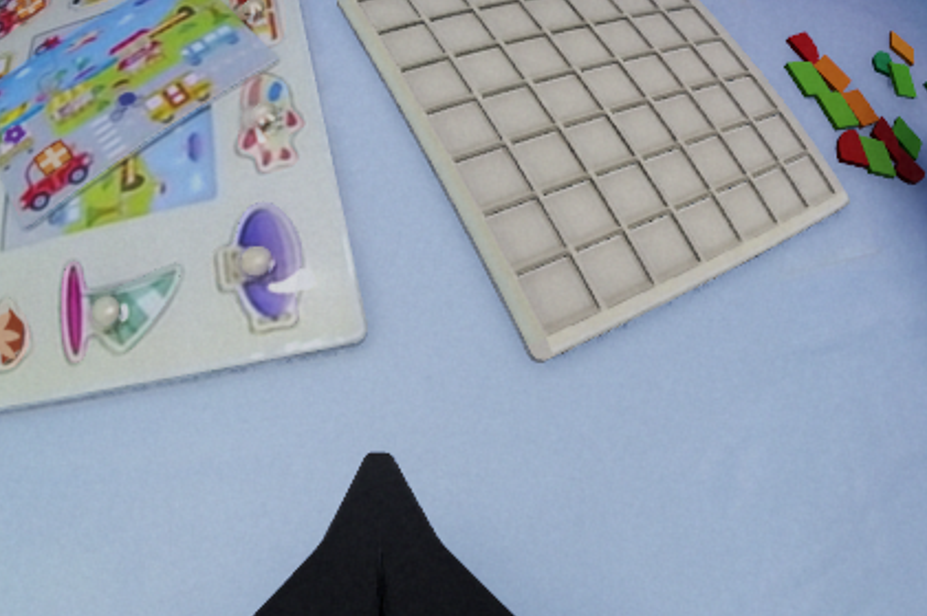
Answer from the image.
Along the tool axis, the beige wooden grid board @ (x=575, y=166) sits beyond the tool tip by 17.0 cm.
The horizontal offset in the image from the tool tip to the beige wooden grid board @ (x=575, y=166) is 9.1 cm to the right.
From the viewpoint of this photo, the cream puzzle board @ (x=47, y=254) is 23.1 cm away.
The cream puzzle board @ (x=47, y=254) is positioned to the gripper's left.
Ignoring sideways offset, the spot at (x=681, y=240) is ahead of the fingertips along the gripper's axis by 14.3 cm.
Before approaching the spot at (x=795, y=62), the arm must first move 26.7 cm to the right and 8.2 cm up.
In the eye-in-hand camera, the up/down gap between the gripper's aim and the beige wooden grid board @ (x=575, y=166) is 1.7 cm up.
